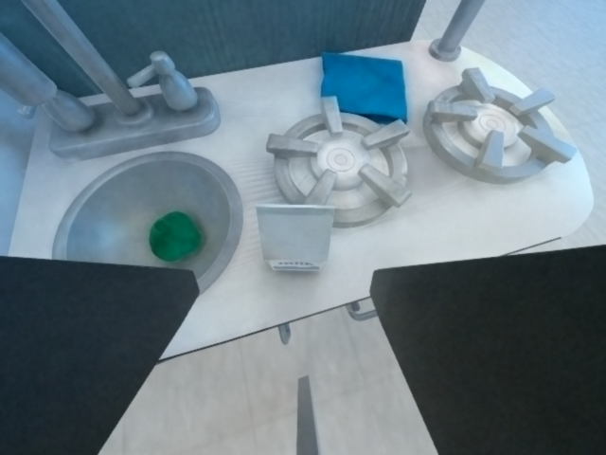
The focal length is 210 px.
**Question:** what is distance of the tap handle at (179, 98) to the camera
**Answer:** The tap handle at (179, 98) sits about 7.9 inches away.

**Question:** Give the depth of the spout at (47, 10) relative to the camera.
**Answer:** Maybe 5.3 inches.

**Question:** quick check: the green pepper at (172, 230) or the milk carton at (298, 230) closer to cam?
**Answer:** The nearer one is the milk carton.

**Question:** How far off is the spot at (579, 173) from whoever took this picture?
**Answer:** The spot at (579, 173) sits about 8.5 inches away.

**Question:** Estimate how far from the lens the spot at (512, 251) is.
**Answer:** Looks like 7.2 inches.

